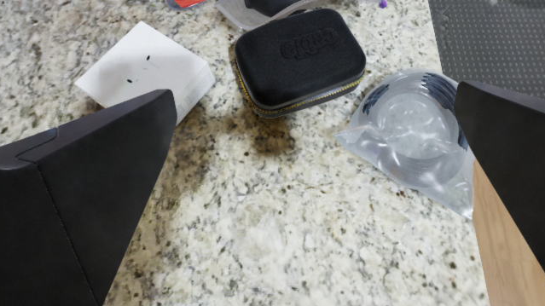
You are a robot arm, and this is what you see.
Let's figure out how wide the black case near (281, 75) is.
13.5 cm

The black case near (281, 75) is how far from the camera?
36.7 cm

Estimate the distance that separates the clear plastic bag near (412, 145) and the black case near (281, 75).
15.4 cm

